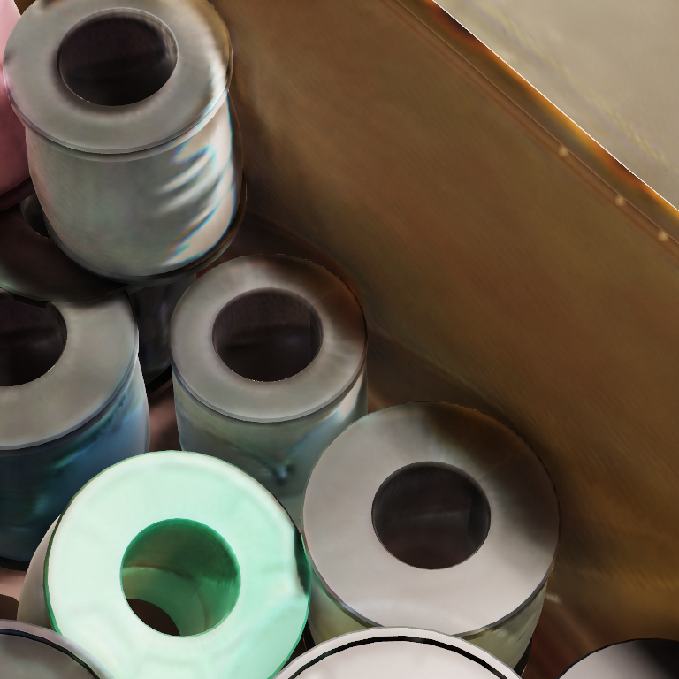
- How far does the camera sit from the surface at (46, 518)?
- 16.2 in
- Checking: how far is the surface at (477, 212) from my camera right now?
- 13.4 in
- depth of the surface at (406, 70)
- 12.9 in
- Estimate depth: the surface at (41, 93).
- 14.4 in
